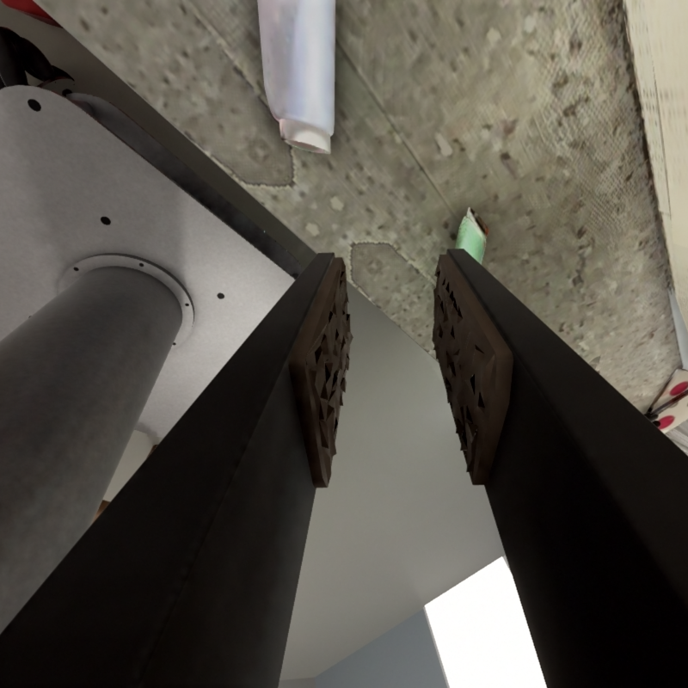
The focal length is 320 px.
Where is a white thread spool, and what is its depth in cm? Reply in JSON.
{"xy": [311, 43], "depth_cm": 9.6}
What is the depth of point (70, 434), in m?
0.286
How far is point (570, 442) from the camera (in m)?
0.027
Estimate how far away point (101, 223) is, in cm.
48.3
